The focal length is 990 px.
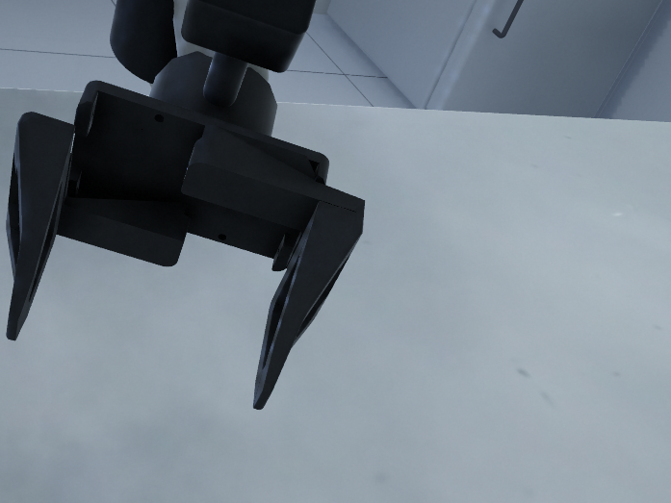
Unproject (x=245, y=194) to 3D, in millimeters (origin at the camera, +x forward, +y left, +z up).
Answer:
(388, 35, 22)

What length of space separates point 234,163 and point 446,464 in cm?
22.1

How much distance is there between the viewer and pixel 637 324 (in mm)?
707

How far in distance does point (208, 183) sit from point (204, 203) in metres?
0.041

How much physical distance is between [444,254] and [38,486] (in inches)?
13.87

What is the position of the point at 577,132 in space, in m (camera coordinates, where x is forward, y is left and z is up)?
(0.955, -0.230, 0.113)

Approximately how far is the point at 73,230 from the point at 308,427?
0.537 feet

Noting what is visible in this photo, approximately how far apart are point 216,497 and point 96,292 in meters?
0.141

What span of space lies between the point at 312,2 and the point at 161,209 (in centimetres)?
12.2

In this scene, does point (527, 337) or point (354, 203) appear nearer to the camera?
point (354, 203)

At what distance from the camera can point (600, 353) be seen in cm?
65.9

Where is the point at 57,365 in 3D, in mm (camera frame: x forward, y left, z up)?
(475, 134, -55)

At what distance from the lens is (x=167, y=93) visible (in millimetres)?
416

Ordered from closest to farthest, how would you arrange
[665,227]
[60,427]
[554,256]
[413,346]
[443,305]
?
[60,427] < [413,346] < [443,305] < [554,256] < [665,227]

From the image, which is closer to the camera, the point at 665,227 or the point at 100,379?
the point at 100,379

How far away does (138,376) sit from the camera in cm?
48.9

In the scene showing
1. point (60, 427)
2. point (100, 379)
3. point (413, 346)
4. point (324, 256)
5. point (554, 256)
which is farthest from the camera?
point (554, 256)

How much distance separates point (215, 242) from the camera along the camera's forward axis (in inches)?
23.68

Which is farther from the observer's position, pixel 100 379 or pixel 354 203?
pixel 100 379

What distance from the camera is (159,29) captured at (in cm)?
45.2

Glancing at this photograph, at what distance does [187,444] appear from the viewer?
46.5 centimetres

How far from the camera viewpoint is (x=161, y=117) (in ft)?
1.298

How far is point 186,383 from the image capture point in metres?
0.497
